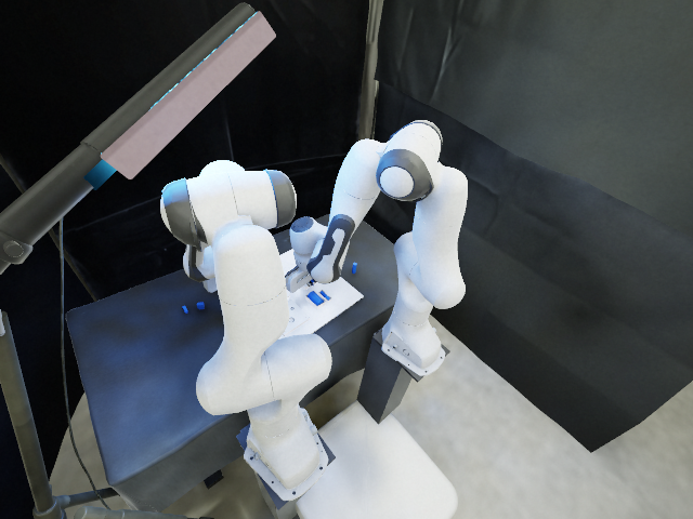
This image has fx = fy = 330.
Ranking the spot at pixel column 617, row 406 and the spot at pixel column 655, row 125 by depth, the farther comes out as the spot at pixel column 617, row 406.
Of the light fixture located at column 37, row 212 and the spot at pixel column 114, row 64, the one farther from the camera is the spot at pixel column 114, row 64.
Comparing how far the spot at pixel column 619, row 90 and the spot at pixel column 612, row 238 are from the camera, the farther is the spot at pixel column 612, row 238.
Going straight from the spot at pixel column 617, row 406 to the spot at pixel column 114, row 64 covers 242.6 cm.
